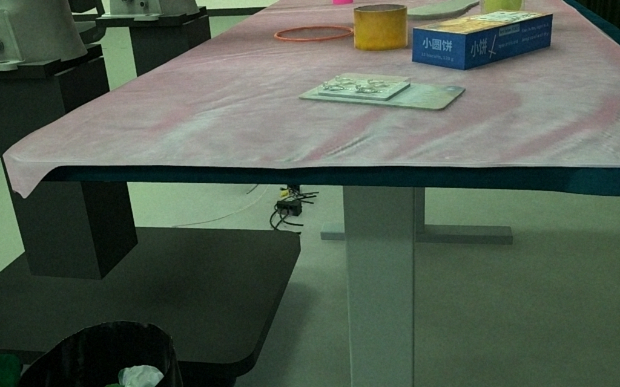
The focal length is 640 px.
Of the insole at (449, 9) and the orange ring at (315, 40), the one nearer the lens is the orange ring.
The distance from the camera to the surface at (364, 158) is 0.56 metres.
From the viewpoint of this photo, the surface at (176, 286) is 1.47 metres away.
The nearer to the camera, of the surface at (146, 293) and the surface at (381, 125), is the surface at (381, 125).
From where the picture was taken, the surface at (13, 171) is about 0.62 metres away.
The surface at (344, 11) appears at a camera distance of 1.46 metres.
